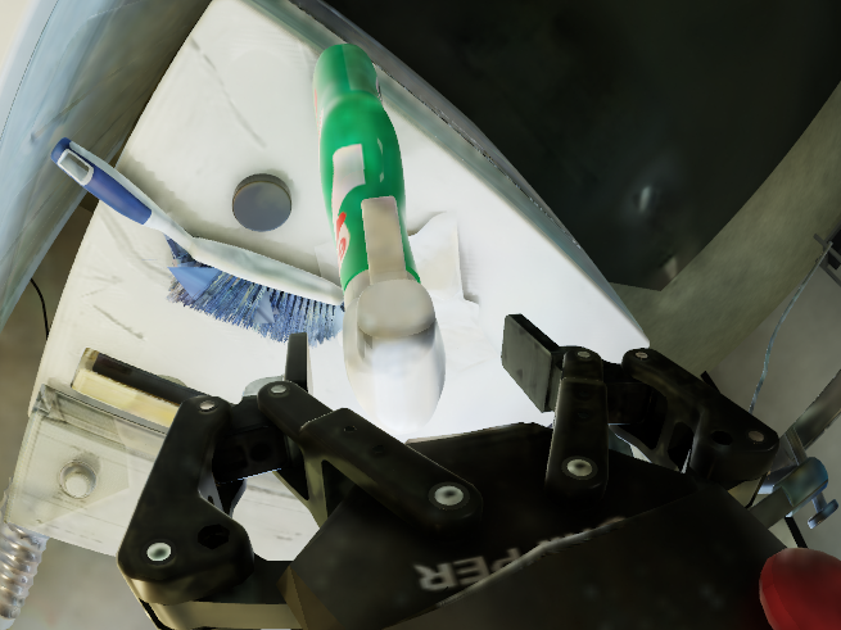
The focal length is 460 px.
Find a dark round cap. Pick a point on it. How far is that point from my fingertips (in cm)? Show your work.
Where the fingertips would meet: pixel (406, 339), depth ≈ 17.2 cm
Dark round cap: pixel (257, 196), depth ≈ 36.6 cm
Forward = object depth - fingertip depth = 36.6 - 17.2 = 19.4 cm
Right of the fingertips ≈ -10.5 cm
Down from the fingertips ≈ -8.6 cm
Distance = √(forward² + right² + down²) = √(19.4² + (-10.5)² + (-8.6)²) = 23.7 cm
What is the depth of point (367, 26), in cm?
113.7
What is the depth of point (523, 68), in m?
1.268
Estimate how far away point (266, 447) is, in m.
0.108
